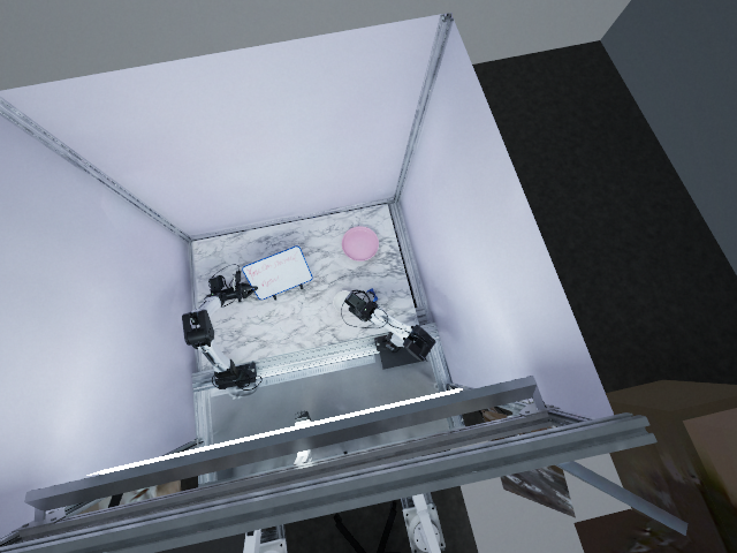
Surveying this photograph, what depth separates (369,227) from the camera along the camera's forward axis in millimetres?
1674

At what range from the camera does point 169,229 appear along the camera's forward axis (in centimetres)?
146.6

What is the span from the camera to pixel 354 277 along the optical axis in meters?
1.594

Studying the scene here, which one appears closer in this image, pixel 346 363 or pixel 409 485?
pixel 409 485

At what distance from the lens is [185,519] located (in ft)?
1.472

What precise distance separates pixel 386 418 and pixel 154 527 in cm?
44.5

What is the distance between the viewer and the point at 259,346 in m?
1.477

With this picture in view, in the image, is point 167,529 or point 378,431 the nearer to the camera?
point 167,529

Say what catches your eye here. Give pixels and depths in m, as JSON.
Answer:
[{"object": "whiteboard", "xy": [295, 269], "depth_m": 1.494}, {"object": "pink plate", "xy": [362, 242], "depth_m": 1.642}]

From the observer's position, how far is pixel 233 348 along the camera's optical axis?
146.8 centimetres

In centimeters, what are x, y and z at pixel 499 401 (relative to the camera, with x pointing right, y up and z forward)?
(30.4, -29.4, 73.2)

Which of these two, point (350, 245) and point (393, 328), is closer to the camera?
point (393, 328)

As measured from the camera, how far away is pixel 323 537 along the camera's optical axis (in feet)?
6.281

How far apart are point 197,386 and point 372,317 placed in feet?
3.129

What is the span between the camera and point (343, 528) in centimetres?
185.5

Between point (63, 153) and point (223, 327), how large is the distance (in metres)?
0.915

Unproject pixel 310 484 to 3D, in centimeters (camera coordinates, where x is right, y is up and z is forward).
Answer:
(-9.8, -34.5, 49.3)

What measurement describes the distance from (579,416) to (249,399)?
1.299 metres
